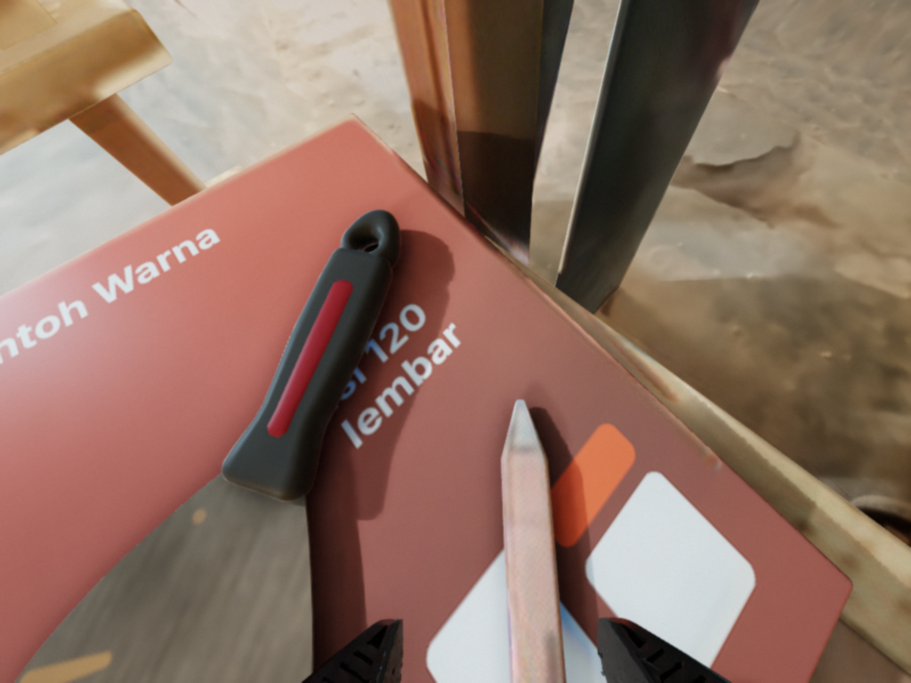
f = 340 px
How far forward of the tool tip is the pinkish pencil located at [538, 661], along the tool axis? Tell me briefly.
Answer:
Roughly 23 millimetres.
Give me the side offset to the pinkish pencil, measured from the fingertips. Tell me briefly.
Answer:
From here, 15 millimetres to the right.
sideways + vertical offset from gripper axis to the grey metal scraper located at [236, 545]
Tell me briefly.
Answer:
Move 84 millimetres to the left and 13 millimetres down.
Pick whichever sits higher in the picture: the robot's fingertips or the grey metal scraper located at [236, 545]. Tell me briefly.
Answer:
In the picture, the grey metal scraper located at [236, 545] appears higher than the robot's fingertips.
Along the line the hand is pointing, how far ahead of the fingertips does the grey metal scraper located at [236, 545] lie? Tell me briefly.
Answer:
Looks like 40 millimetres.
